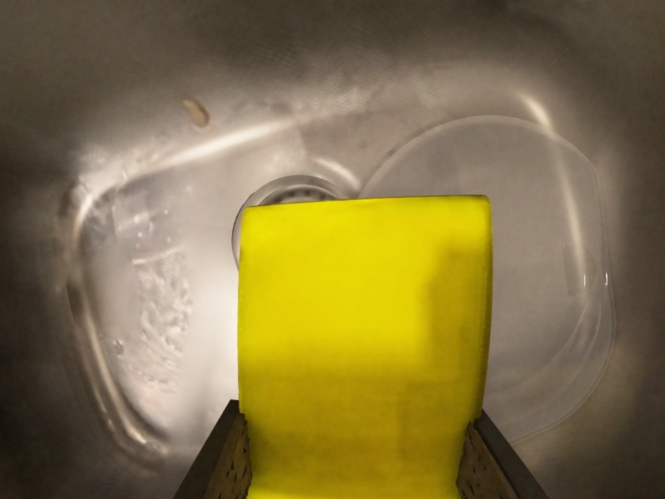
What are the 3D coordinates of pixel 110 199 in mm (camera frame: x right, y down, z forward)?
(-175, -39, 201)

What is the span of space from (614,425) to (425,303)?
0.19 metres

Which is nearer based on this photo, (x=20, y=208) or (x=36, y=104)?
(x=36, y=104)

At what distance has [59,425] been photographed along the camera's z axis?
0.485 feet

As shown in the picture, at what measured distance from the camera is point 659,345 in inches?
4.37

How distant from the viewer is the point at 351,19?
0.13 m

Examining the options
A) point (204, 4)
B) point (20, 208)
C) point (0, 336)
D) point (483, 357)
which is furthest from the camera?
point (20, 208)

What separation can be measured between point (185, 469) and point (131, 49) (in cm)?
28.8

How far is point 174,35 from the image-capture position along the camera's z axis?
0.357 feet

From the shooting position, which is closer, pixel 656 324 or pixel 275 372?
pixel 275 372

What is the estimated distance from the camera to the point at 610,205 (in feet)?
0.49

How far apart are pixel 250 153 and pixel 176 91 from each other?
6.5 centimetres

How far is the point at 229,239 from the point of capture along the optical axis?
7.80 inches

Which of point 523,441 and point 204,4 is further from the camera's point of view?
point 523,441

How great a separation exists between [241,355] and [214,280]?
0.13 meters

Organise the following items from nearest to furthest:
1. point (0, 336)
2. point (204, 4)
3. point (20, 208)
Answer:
point (204, 4)
point (0, 336)
point (20, 208)

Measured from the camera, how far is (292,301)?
0.08m

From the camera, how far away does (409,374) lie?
0.08 metres

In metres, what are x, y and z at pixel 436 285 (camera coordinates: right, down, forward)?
(0.027, 0.009, 0.078)

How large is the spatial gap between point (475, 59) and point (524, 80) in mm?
41

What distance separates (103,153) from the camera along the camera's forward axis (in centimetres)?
17.9

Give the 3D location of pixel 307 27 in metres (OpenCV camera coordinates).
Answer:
(-0.013, -0.113, 0.130)

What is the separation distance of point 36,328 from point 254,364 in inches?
8.79
